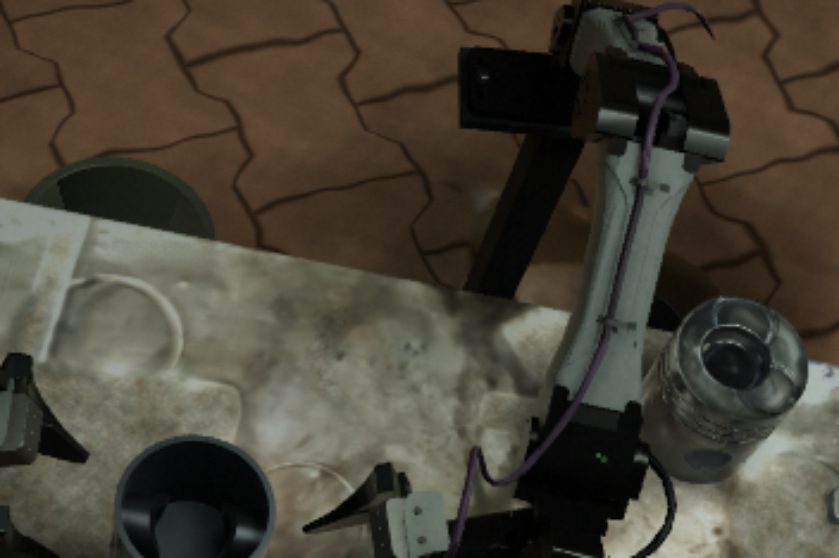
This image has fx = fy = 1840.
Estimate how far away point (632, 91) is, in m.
1.252
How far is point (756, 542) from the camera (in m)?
1.529
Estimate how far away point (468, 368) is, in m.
1.551
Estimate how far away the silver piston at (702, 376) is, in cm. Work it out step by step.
Actual span ≈ 11.0 cm
Endpoints: (665, 345), (771, 433)
Span in pixels = √((771 - 665)² + (433 - 345)²) = 138 px
Depth = focal length × actual span / span in pixels = 1840 × 11.0 / 138 = 146.7 cm
